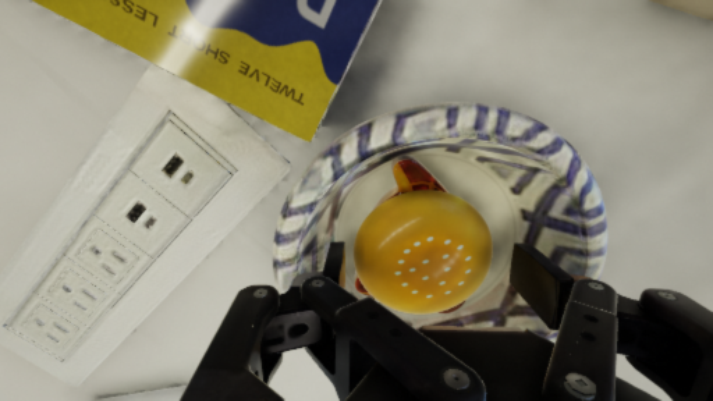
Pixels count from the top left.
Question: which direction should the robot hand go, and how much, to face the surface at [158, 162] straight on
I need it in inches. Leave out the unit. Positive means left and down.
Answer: (5.5, -1.8)

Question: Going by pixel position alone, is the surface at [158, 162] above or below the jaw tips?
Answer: above

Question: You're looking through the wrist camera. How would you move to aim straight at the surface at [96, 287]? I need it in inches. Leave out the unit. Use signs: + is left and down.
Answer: (7.8, 1.4)

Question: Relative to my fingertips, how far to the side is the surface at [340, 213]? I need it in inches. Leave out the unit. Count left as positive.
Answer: 1.7

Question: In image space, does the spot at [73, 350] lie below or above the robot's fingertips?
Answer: below

